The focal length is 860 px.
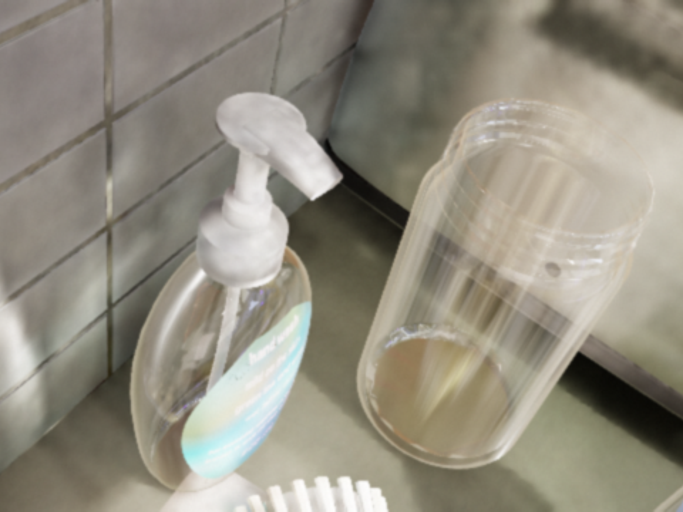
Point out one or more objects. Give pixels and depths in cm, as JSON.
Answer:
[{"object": "hand soap bottle", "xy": [209, 416], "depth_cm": 29.3}, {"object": "clear container", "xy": [515, 189], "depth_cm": 35.9}]

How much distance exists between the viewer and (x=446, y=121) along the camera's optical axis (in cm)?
38.4

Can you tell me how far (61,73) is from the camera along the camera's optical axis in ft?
0.797

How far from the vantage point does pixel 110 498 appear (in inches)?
13.44

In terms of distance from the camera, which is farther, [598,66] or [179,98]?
[598,66]

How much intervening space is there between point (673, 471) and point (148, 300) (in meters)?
0.253

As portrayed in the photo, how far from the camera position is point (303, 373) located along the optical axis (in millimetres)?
401

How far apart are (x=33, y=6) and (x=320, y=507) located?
18.8cm

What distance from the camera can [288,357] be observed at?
31.0 centimetres

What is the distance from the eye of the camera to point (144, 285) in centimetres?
35.9

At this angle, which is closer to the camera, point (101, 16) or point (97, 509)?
point (101, 16)

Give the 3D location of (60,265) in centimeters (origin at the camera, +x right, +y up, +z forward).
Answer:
(-9.7, -0.3, 29.5)

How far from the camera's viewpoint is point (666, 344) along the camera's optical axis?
37.2 cm

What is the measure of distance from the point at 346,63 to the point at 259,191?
182 mm

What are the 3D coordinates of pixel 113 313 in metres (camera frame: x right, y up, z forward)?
(-0.093, -0.023, 0.349)

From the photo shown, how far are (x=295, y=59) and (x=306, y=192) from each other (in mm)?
151

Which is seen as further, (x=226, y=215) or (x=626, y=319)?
(x=626, y=319)

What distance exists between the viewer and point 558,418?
412 mm
